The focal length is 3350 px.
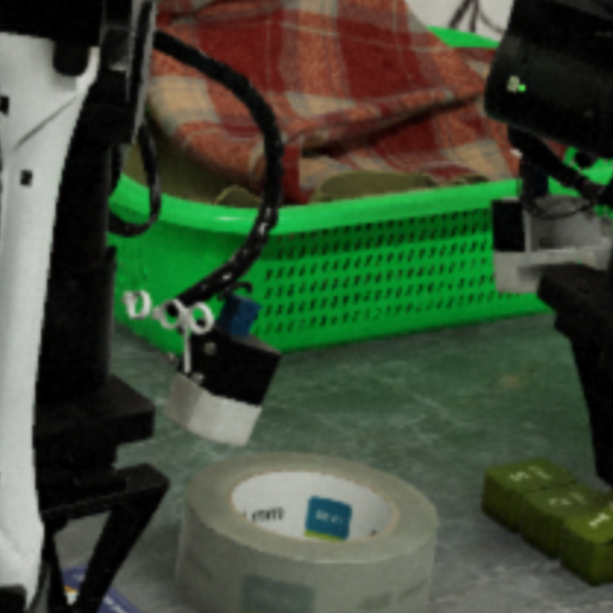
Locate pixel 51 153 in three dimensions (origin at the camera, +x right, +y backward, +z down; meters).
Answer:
(-0.082, -1.083, -0.049)

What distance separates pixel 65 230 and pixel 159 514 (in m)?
0.277

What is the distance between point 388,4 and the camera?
6.504 feet

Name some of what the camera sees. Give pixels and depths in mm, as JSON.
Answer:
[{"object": "green box", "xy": [605, 526], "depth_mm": 1578}, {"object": "clear tape roll", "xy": [250, 538], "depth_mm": 1484}]

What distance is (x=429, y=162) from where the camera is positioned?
1948 millimetres

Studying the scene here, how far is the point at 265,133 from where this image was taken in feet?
4.763

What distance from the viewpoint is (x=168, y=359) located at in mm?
1455

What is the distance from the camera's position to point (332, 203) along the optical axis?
173.5cm

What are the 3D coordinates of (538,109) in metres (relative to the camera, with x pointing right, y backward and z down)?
(0.105, -1.512, -0.089)

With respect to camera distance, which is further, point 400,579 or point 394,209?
point 394,209

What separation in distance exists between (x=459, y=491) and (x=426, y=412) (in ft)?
0.317

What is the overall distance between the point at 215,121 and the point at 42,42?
797 mm

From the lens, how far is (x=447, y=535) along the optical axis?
1612 mm

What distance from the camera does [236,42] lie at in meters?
1.919

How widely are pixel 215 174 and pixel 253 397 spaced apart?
40.3 centimetres

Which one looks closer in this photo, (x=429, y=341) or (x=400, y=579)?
(x=400, y=579)

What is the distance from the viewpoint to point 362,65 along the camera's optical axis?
77.02 inches
